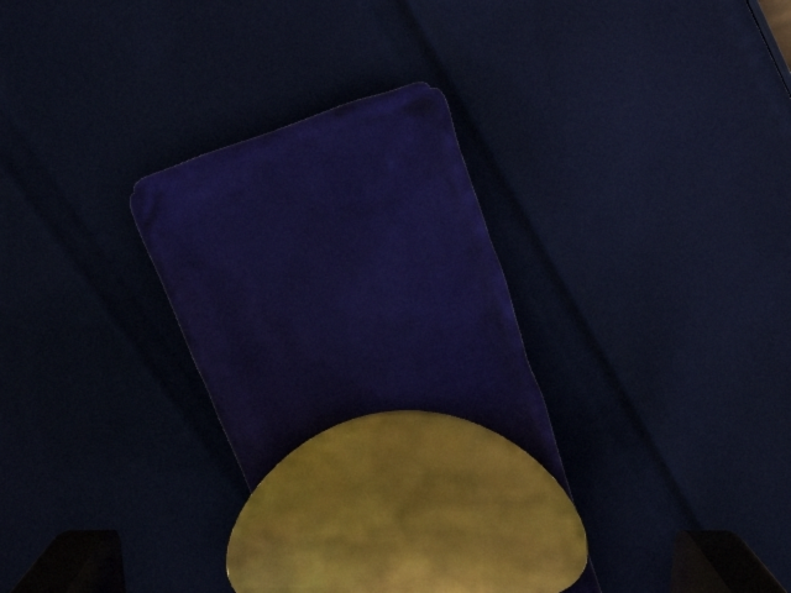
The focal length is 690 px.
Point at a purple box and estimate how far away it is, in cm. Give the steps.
Position in the image: (288, 336)
Endpoints: (207, 389), (508, 290)
Size in the image = √((508 - 207)² + (389 - 290)²) = 317 px
True size ≈ 4.8 cm
Depth = focal length · true size / size in the image = 690 · 4.8 / 317 = 10.4 cm
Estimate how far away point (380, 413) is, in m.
0.106
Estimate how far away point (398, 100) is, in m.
0.097
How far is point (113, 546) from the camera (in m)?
0.087
